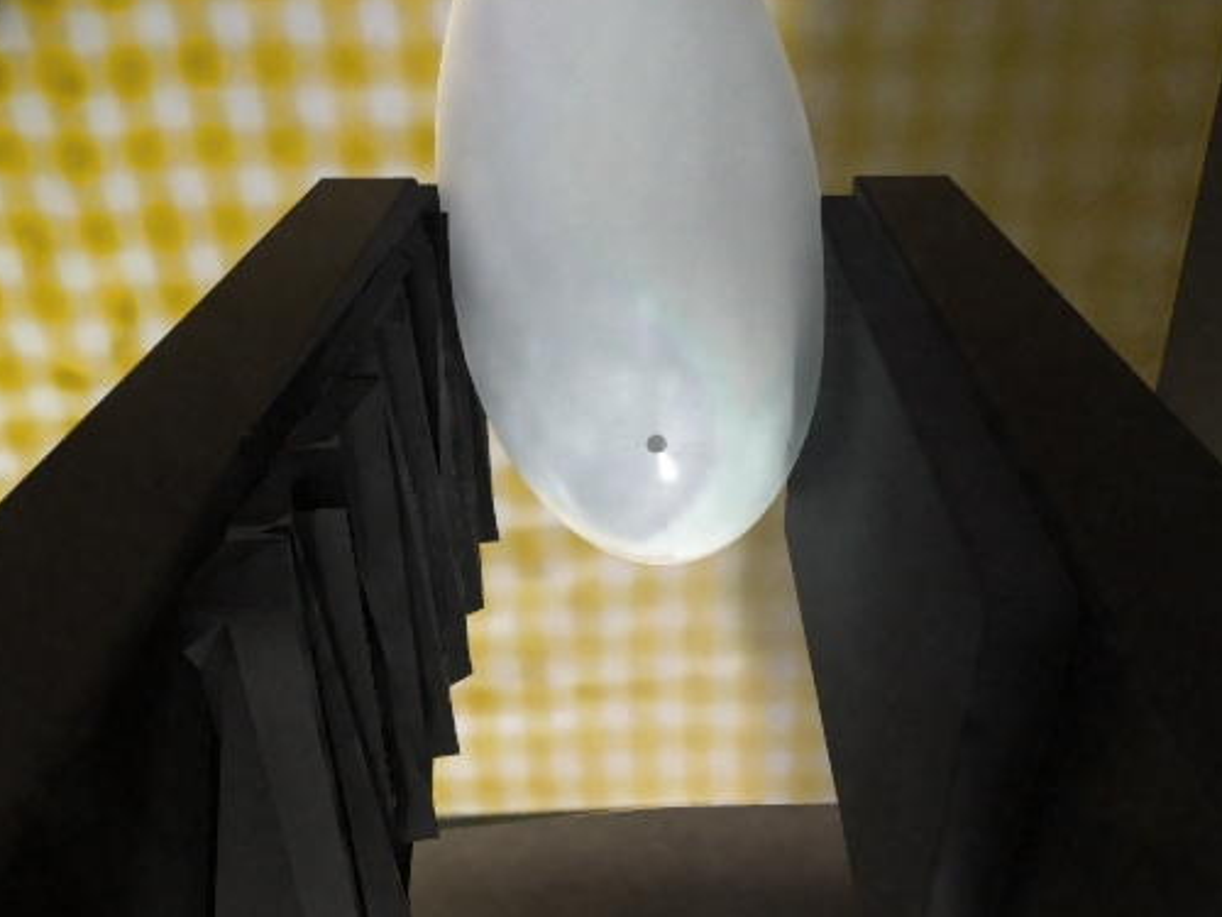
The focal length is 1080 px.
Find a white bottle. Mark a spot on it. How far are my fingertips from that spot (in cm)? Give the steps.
Where the fingertips would meet: at (636, 375), depth ≈ 8.0 cm
White bottle: at (631, 81), depth ≈ 5.7 cm
Ahead = object depth − fingertip depth = 5.7 − 8.0 = -2.3 cm
Right of the fingertips ≈ 0.0 cm
Down from the fingertips ≈ -1.2 cm
Distance = √(ahead² + right² + down²) = √((-2.3)² + 0.0² + (-1.2)²) = 2.6 cm
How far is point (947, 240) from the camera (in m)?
0.061
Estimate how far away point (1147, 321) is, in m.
0.309
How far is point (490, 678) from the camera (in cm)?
36.7
